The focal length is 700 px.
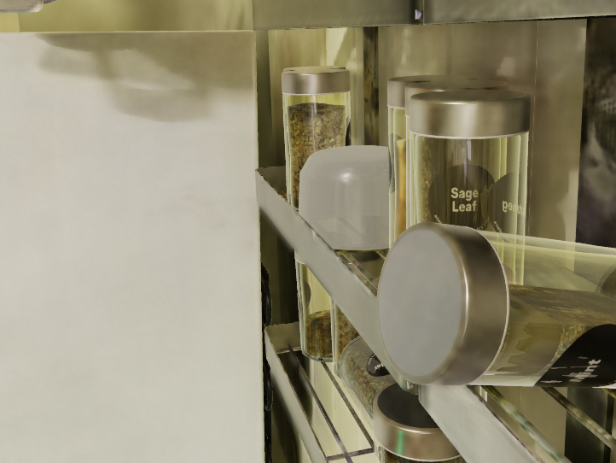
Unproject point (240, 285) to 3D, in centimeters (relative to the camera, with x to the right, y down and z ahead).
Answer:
(-6.7, 5.3, 69.2)

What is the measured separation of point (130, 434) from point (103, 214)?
22.5 cm

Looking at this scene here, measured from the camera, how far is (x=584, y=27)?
27.0cm

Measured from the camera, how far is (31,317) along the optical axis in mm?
651

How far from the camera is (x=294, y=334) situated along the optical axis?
57.2cm

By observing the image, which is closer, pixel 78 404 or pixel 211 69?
pixel 211 69

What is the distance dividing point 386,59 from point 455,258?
0.323 meters

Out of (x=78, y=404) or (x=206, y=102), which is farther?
(x=78, y=404)

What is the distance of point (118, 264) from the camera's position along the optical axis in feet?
2.155

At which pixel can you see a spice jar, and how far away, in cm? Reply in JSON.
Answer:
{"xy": [552, 296], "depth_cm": 18.7}

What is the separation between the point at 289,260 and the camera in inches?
34.05

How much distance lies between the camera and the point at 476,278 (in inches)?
6.97

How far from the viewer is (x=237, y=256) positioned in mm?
683

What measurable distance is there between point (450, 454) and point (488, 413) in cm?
9.5

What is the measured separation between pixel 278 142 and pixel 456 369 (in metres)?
0.698

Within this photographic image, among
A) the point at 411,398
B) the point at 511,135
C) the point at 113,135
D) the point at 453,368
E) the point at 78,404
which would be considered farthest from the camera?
the point at 78,404

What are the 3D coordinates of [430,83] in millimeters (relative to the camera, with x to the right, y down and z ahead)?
(54, -66, 311)

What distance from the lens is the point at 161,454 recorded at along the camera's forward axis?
720 mm
